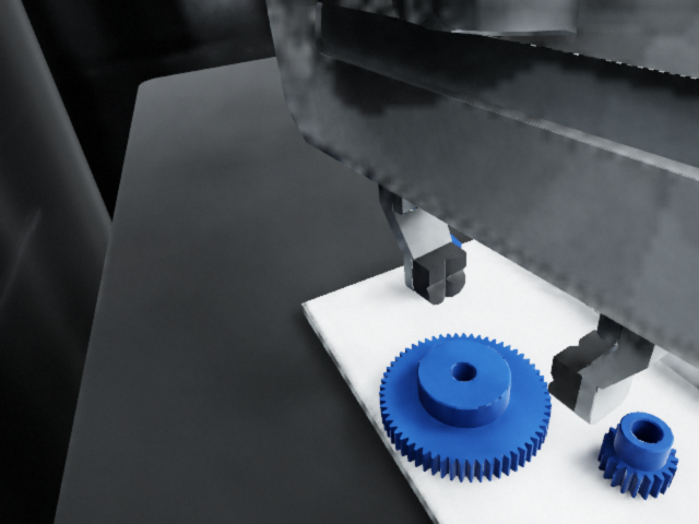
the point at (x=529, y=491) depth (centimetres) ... 18.2
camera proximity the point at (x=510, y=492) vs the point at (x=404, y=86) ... point at (x=404, y=86)
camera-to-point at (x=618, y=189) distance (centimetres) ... 10.5
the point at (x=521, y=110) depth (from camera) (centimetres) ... 12.1
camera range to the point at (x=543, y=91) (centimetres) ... 11.4
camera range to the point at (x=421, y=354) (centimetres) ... 22.3
